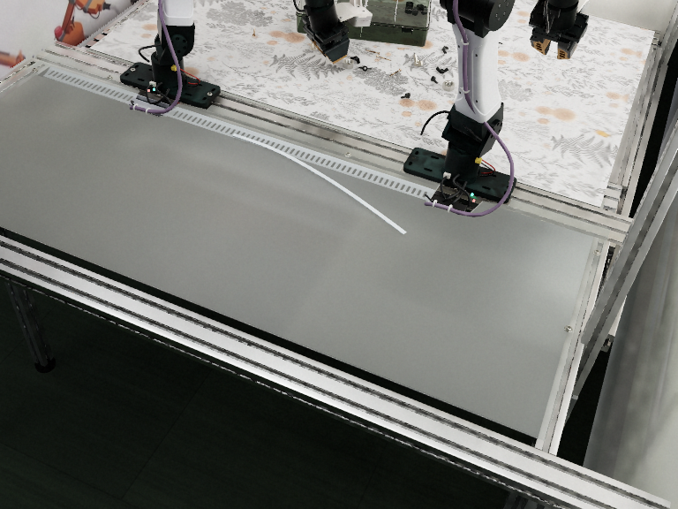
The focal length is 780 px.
The white strip seen at 327,178 is how far from the camera? A rough figure will do. Answer in a sentence.
=> Measured from the camera, the white strip seen at 327,178 is 1.4 m away.
From point 466,120, how far is the white strip seen at 327,178? A rough figure will do. Answer in a sentence.
=> The actual distance between point 466,120 and the white strip seen at 327,178 is close to 0.3 m.
How much farther away does point 638,202 sit than point 515,180? A rough figure will do. Answer in a sentence.
=> From the camera, point 638,202 is more distant than point 515,180 by 1.2 m.
What depth would a depth sensor at the camera report for point 353,55? A rough figure will do. Tell me briefly.
=> Point 353,55 has a depth from the camera of 1.7 m.
Find which of point 466,120 and point 600,65 lies farther from the camera. Answer in a sentence.
=> From the camera's viewpoint, the farther of point 466,120 and point 600,65 is point 600,65.
Give me the range from the camera to point 2,374. A rough figure will do. Tell me briefly.
=> The distance from the camera to point 2,374 is 2.0 m.
If I drew a straight line from point 600,65 to point 353,55, how long would it be? A rough figure will do. Tell me briefly.
=> The distance separating point 600,65 and point 353,55 is roughly 0.6 m.
